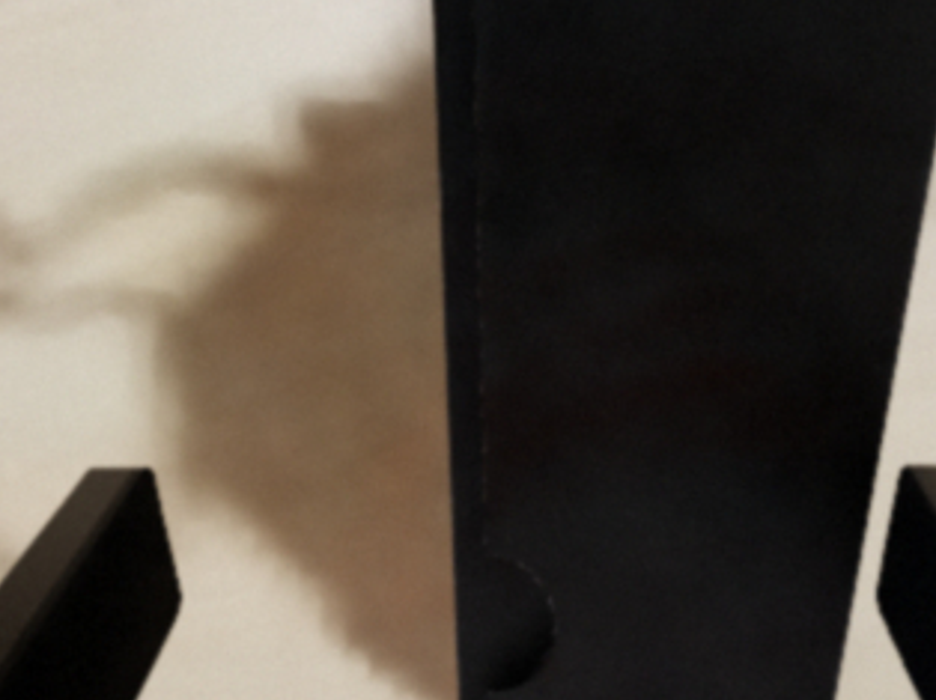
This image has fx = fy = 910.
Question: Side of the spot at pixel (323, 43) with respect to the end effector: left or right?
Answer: left

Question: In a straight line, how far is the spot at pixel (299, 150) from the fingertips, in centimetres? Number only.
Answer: 15.0

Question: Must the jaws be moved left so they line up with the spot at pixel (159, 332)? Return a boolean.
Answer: True

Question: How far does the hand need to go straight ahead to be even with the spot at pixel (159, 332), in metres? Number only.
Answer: 0.137

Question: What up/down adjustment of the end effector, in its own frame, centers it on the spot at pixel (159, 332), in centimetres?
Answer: 4.8 down

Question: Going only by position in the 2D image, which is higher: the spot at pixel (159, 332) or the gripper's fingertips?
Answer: The spot at pixel (159, 332)

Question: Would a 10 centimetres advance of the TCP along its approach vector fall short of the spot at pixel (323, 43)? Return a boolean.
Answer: True

